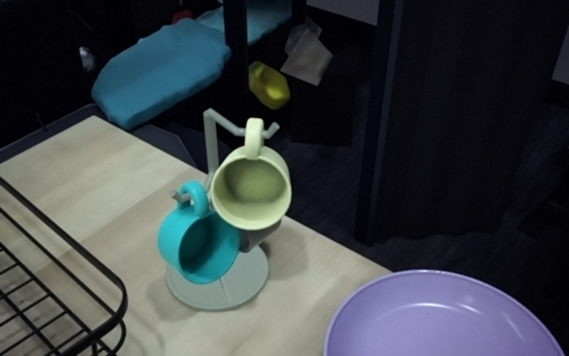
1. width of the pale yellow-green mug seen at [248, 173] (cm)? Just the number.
5.9
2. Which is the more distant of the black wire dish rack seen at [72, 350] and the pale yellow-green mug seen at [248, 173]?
pale yellow-green mug
